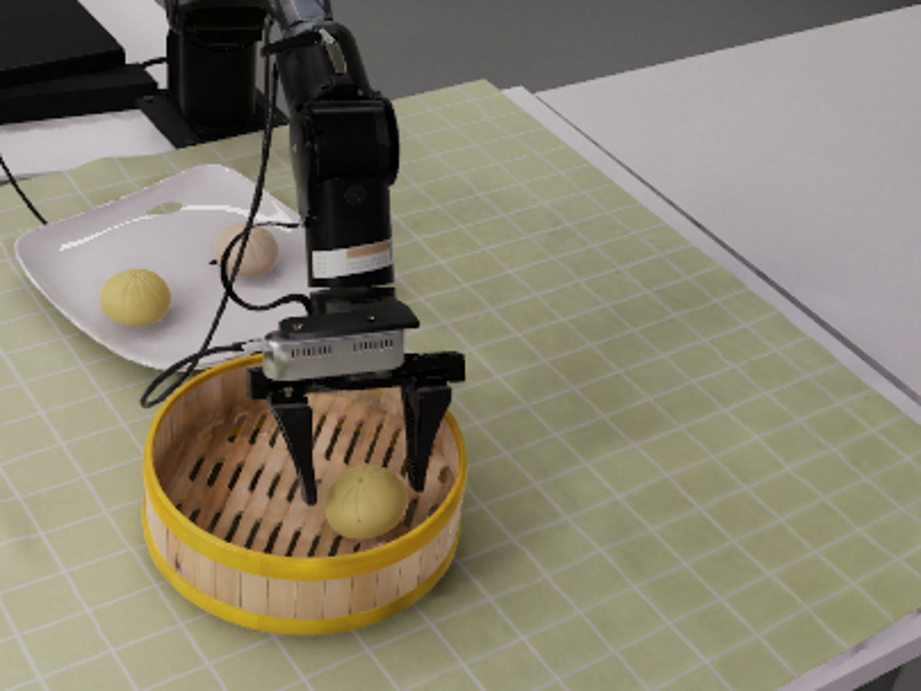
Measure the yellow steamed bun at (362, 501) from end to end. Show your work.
True span ≈ 5.4 cm
Edge pixels: (326, 501), (408, 501)
Apparent span = 408 - 326 = 82 px
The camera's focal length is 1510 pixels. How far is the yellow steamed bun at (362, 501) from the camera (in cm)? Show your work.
Depth = focal length * true span / apparent span = 1510 * 5.4 / 82 = 99.4 cm
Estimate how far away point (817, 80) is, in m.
1.685
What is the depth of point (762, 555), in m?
1.082
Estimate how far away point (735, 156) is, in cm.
153.2
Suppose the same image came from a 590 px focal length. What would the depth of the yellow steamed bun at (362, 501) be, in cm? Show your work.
Depth = focal length * true span / apparent span = 590 * 5.4 / 82 = 38.9 cm
